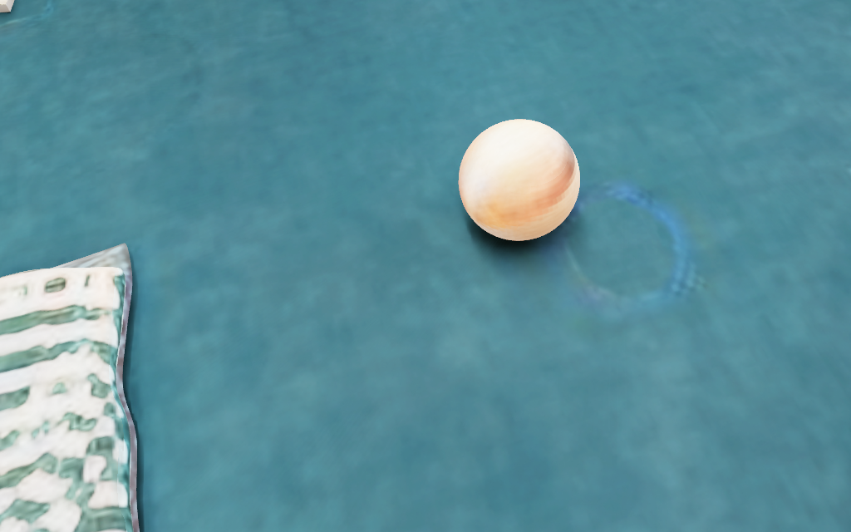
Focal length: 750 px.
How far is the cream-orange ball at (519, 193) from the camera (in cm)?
38.4
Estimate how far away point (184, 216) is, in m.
0.440
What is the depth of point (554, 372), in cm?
37.7
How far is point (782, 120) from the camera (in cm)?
45.9
